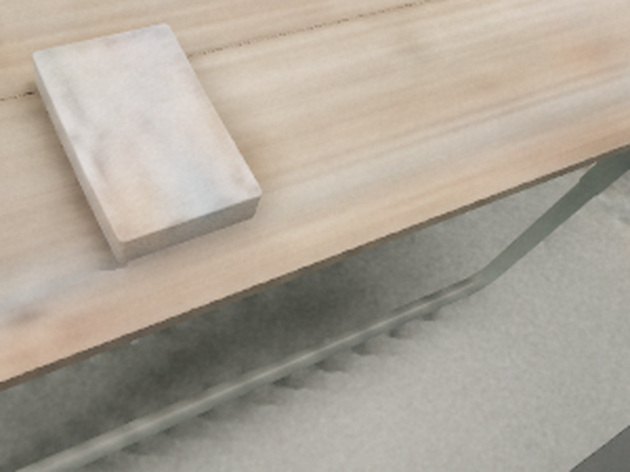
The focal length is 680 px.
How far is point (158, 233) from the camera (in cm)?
31.5
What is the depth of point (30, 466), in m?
0.671
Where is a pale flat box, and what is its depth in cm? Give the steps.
Location: (118, 118)
Endpoints: (71, 167), (211, 104)
Span in the image = sqrt((211 - 71)^2 + (167 - 104)^2) = 154 px
Actual span ≈ 7.6 cm
Depth = focal length * actual span / span in the image = 680 * 7.6 / 154 = 33.6 cm
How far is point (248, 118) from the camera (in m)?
0.380
